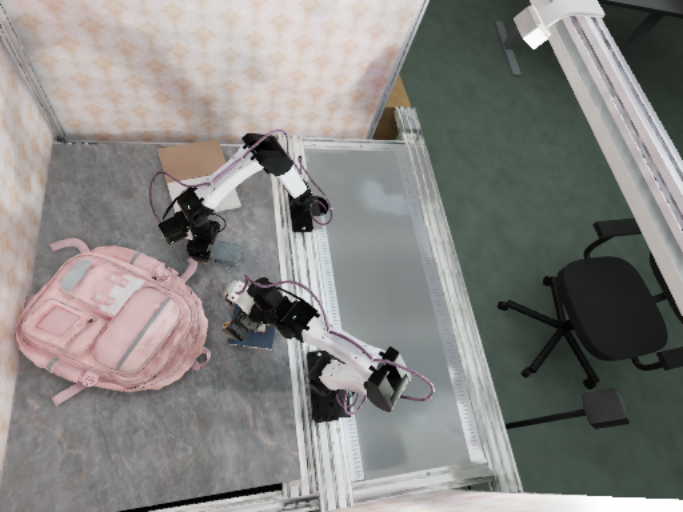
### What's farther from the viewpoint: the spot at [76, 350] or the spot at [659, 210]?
The spot at [76, 350].

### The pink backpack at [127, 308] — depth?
1.189 m.

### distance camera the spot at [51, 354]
1.123 m.

